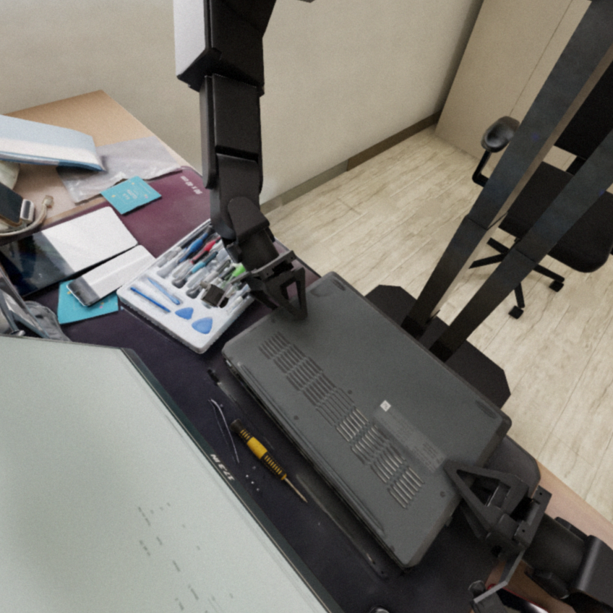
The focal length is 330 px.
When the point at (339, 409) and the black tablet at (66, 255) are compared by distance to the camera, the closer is the point at (339, 409).
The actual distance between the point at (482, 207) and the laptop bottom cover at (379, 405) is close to 36 centimeters.
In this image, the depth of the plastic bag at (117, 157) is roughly 82 centimeters.
